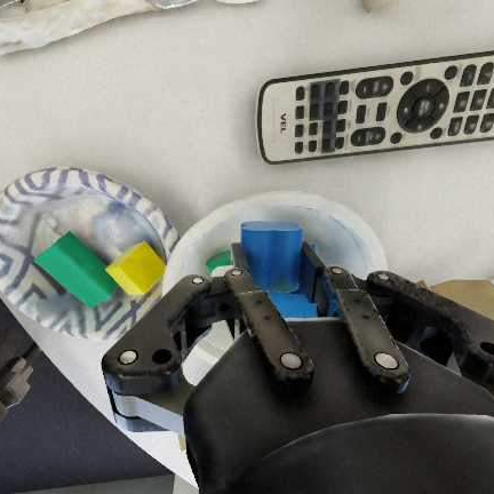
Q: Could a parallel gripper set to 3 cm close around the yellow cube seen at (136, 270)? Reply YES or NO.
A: NO
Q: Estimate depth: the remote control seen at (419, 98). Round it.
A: ~16 cm
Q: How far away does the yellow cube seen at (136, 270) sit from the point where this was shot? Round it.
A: ~20 cm
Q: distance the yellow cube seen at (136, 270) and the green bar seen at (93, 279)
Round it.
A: ~4 cm
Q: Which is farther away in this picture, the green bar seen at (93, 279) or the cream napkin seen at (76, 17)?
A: the green bar
